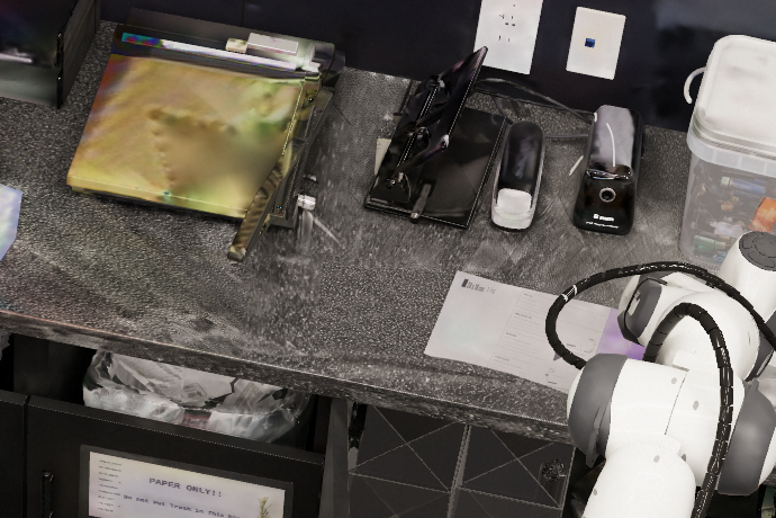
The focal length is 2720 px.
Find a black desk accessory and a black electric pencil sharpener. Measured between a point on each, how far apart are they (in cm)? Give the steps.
Black desk accessory: at (450, 148), depth ≈ 380.4 cm
Black electric pencil sharpener: at (617, 170), depth ≈ 366.6 cm
Gap across the image ≈ 22.7 cm
Depth gap = 380.4 - 366.6 = 13.8 cm
Distance = √(gap across the image² + depth gap²) = √(22.7² + 13.8²) = 26.6 cm
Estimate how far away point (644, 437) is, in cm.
271.9
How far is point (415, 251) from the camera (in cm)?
366.0
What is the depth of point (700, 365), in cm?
278.4
